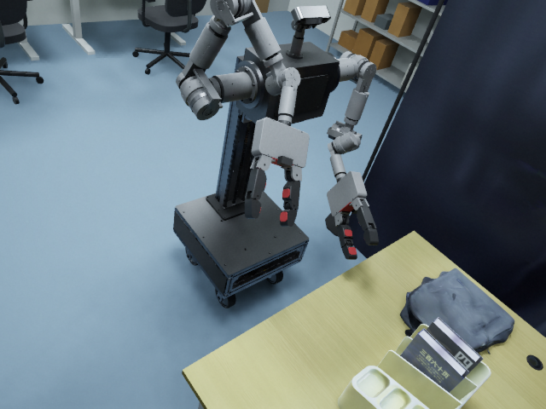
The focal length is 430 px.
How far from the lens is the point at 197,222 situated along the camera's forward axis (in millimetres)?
2168

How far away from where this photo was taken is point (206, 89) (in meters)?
1.351

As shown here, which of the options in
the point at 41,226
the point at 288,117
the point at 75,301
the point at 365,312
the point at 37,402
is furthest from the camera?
the point at 41,226

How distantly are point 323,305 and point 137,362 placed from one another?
1009mm

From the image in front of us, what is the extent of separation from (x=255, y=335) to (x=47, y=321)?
4.039 ft

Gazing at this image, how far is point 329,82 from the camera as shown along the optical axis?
1.664 metres

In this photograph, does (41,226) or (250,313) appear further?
(41,226)

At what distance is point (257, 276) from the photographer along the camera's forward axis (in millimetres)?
2164

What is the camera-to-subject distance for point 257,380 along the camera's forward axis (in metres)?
1.281

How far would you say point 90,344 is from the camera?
201.5 centimetres

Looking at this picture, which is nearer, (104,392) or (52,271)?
(104,392)

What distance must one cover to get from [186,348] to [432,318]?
3.904 ft

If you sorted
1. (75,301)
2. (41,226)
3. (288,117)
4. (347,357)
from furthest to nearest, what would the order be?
1. (41,226)
2. (75,301)
3. (347,357)
4. (288,117)

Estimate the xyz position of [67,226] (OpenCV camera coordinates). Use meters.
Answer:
(-1.205, 0.128, 2.508)

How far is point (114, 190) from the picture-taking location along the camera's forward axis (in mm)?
2807

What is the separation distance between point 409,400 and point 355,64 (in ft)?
4.244

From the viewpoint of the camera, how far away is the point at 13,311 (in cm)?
205.8

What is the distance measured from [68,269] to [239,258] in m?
0.970

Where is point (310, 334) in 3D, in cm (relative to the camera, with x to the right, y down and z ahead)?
(12.8, 43.8, 143.8)

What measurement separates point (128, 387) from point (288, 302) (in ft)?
3.070

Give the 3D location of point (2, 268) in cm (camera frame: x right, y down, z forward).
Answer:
(-140.1, 33.4, 221.6)

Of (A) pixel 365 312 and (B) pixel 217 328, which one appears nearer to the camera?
(A) pixel 365 312

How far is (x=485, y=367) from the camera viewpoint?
4.139 feet
